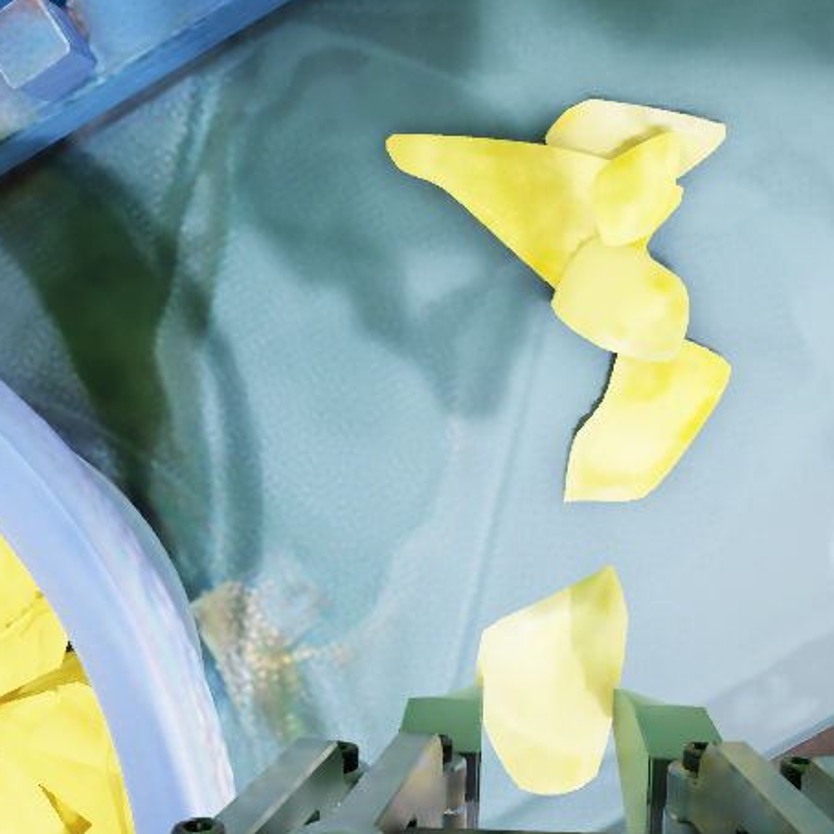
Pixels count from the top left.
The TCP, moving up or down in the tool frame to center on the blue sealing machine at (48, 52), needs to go 15 centimetres up.
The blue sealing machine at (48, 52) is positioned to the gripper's left.
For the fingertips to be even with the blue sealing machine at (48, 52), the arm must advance 9 centimetres.
